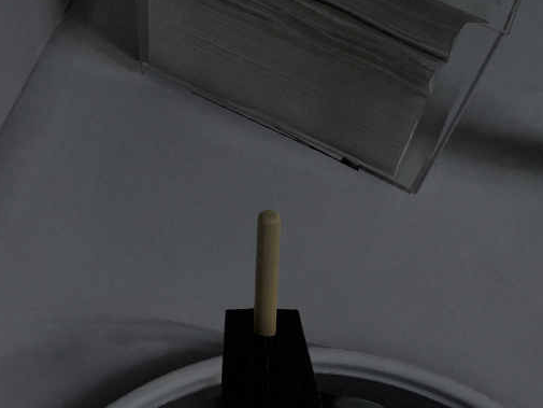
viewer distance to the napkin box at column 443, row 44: 17.1 in
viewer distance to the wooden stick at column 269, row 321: 4.4 in
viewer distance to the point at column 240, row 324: 4.7 in
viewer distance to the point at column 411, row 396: 17.3 in
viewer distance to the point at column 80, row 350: 17.7 in
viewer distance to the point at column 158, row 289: 19.0 in
